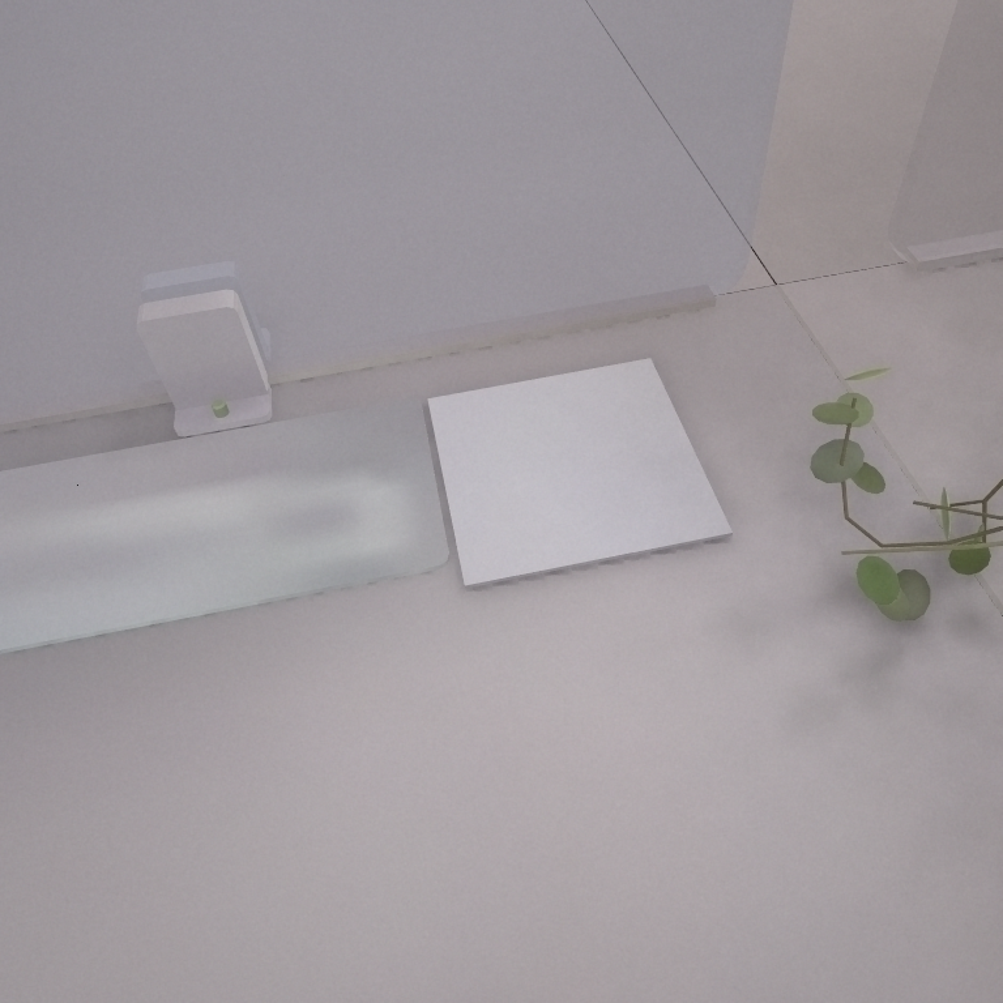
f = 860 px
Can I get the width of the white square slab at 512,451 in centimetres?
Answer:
8.7 centimetres
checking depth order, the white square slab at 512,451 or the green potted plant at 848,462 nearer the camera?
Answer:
the green potted plant
